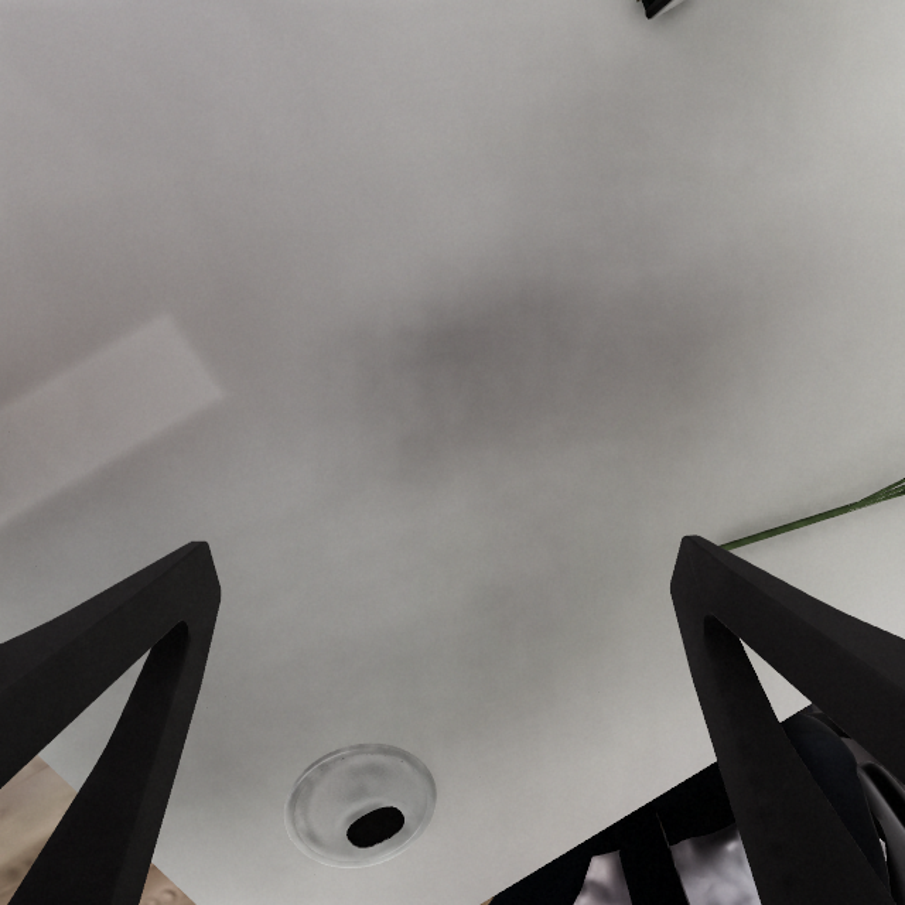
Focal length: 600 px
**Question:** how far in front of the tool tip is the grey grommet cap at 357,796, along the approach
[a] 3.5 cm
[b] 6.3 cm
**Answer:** b

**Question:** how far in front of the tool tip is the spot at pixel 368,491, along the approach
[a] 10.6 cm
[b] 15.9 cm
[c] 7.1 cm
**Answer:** a

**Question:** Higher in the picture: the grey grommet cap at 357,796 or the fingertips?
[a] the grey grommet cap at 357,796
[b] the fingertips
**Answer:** b

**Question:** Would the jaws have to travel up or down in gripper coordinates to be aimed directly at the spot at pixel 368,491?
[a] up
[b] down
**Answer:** b

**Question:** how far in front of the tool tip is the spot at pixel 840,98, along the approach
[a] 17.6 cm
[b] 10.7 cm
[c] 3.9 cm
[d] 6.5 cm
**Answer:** a

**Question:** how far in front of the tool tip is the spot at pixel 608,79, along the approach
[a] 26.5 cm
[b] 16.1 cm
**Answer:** b

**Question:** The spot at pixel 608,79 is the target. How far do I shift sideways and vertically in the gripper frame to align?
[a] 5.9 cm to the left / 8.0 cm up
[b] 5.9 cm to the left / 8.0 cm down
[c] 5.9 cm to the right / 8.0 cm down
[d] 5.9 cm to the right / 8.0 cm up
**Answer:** d

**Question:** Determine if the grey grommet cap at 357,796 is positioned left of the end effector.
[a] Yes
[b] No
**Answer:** a

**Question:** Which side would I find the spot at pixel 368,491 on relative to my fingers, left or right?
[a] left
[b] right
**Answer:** a

